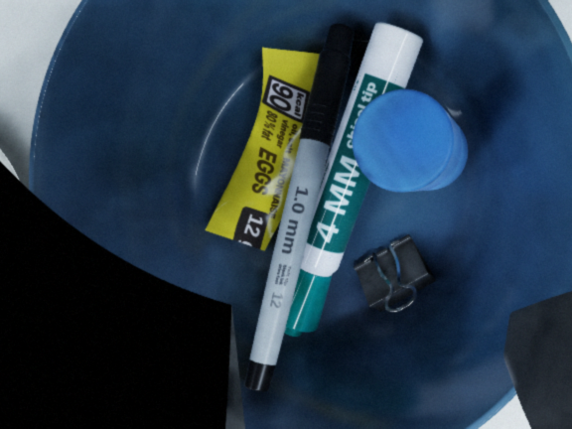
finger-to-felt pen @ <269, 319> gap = 8.5 centimeters
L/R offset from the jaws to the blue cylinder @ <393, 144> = right by 1.6 centimeters
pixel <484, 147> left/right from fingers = right by 5.3 centimeters
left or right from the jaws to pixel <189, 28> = left
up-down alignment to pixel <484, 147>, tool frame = up by 0.3 centimeters
